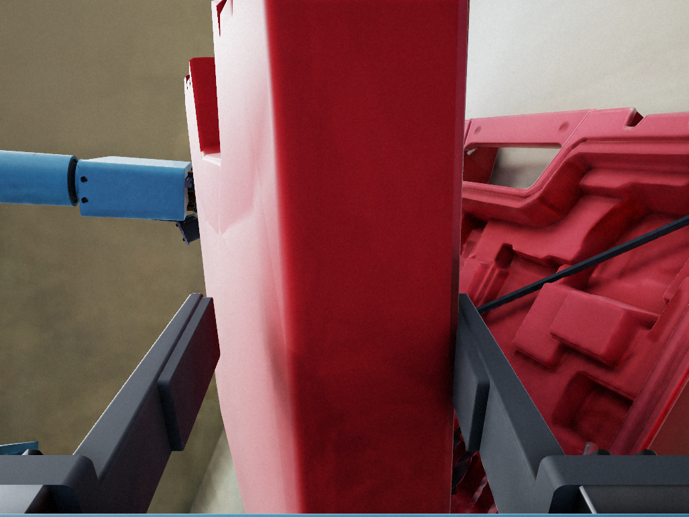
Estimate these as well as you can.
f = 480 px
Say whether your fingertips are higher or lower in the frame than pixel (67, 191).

Lower.

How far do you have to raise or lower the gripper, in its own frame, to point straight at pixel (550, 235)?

0.7 inches down.

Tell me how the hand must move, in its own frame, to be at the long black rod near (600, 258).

5.2 inches to the right; 0.6 inches down; 3.4 inches forward.

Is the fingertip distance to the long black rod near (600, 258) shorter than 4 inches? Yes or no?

No.

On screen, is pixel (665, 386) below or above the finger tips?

Below.

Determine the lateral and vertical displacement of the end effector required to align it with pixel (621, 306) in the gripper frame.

4.9 inches to the right; 0.9 inches down.

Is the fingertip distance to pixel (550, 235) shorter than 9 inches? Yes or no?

Yes.

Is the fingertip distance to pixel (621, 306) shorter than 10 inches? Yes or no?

Yes.

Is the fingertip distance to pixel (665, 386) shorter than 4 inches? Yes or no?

No.

